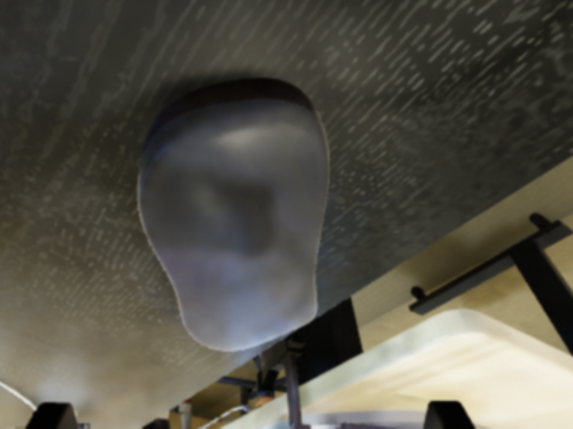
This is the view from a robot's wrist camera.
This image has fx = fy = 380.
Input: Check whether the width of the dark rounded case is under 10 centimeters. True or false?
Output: True.
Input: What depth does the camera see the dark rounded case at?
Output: Approx. 15.6 centimeters.
